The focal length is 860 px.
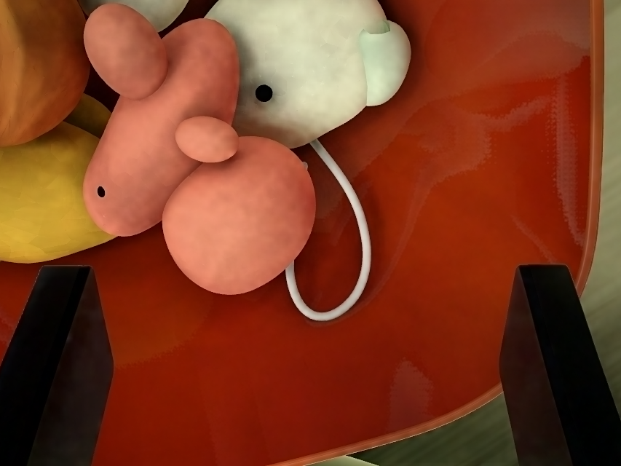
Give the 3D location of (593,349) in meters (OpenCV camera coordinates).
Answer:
(0.034, 0.014, 0.103)

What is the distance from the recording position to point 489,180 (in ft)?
0.61

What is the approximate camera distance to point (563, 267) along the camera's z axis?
115 millimetres

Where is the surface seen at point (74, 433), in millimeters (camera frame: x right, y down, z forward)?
(-30, 25, 108)

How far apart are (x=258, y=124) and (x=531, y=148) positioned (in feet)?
0.20

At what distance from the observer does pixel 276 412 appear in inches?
7.61

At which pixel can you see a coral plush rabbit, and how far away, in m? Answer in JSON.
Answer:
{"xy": [157, 119], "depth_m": 0.168}

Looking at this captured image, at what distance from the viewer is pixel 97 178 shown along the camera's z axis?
0.18 m

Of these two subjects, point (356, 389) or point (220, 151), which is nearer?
point (220, 151)

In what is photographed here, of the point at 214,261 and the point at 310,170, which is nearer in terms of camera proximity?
the point at 214,261

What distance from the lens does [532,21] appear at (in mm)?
158

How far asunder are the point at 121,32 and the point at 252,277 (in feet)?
0.19

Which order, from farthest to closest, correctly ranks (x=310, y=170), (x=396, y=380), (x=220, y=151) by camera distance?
(x=310, y=170), (x=396, y=380), (x=220, y=151)

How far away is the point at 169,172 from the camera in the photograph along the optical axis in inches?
6.78

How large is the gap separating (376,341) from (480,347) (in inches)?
0.99

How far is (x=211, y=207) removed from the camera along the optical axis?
171mm

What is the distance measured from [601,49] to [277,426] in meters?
0.10

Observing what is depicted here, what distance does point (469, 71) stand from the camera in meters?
0.18
